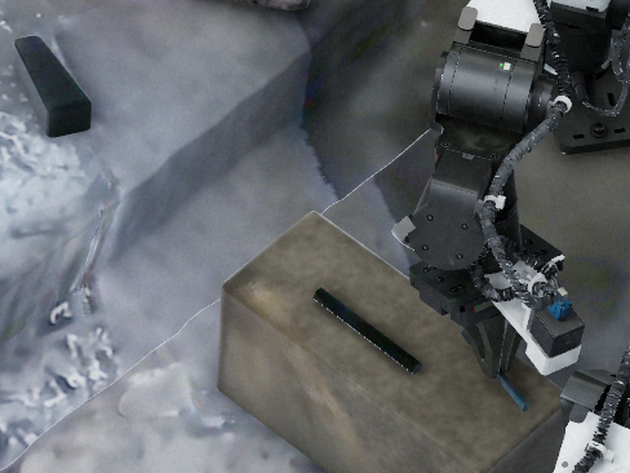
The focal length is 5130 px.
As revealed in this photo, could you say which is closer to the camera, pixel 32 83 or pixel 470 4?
pixel 470 4

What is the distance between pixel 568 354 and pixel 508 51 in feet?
0.758

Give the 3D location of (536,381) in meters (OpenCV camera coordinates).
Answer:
(0.170, 0.111, 3.932)

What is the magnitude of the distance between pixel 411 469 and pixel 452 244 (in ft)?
0.864

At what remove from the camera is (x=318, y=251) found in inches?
157.71

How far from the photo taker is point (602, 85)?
168.73 inches

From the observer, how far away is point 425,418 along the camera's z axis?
3.904 m

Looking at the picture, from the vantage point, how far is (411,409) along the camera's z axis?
12.826ft

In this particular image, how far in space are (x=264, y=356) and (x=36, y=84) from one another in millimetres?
372

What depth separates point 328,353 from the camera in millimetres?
3941

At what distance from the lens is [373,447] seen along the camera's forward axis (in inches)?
155.88

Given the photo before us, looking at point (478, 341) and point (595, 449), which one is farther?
point (478, 341)

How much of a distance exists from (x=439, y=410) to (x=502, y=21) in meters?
0.323

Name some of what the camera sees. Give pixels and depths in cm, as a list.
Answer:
- dark hexagonal bar (409, 365): 392.5 cm

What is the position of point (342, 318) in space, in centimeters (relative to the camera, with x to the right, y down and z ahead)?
(2.1, 6.3, 395.5)

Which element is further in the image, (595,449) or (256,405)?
(256,405)

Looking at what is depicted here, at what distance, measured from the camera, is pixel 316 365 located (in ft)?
12.953

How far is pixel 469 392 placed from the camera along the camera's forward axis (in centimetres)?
392.3
